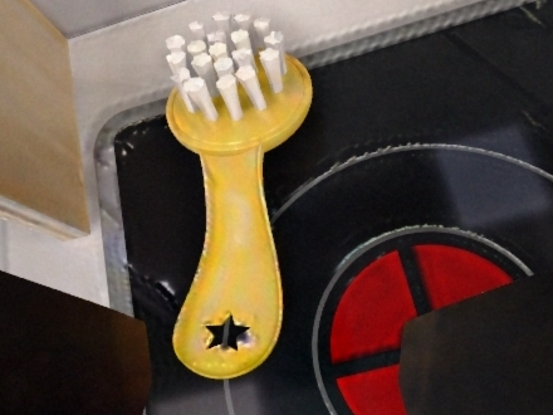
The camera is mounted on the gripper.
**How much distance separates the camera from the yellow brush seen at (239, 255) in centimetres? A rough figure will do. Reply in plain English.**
Looking through the camera, the yellow brush seen at (239, 255) is about 15 centimeters away.

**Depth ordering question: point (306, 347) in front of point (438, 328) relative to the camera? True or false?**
false

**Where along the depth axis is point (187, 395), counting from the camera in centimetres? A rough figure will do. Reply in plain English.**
Along the camera's viewing axis, point (187, 395) is 15 centimeters out.

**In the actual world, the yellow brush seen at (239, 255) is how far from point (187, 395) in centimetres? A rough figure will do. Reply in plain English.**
Taking depth into account, the yellow brush seen at (239, 255) and point (187, 395) are 4 centimeters apart.

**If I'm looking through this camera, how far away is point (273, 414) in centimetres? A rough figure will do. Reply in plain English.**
The distance from the camera to point (273, 414) is 14 centimeters.

